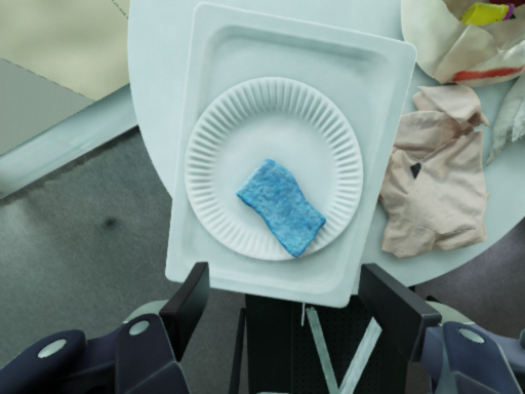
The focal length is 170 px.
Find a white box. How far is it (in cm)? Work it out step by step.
Position in the image: (281, 49)
Endpoints: (256, 295), (307, 21)
Apparent size = sqrt((307 - 256)^2 + (295 - 21)^2) = 279 px
Actual size ≈ 35.0 cm
Depth = focal length * actual size / apparent size = 170 * 35.0 / 279 = 21.3 cm
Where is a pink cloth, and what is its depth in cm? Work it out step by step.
Position in the image: (416, 184)
Endpoints: (434, 87), (434, 249)
Apparent size = 249 - 87 = 162 px
Actual size ≈ 33.7 cm
Depth = focal length * actual size / apparent size = 170 * 33.7 / 162 = 35.4 cm
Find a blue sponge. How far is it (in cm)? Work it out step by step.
Position in the image: (281, 197)
Endpoints: (253, 172), (313, 239)
Apparent size = sqrt((313 - 253)^2 + (239 - 172)^2) = 90 px
Actual size ≈ 11.1 cm
Depth = focal length * actual size / apparent size = 170 * 11.1 / 90 = 21.0 cm
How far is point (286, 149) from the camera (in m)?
0.215
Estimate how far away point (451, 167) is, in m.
0.353
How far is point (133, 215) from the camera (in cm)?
114.5
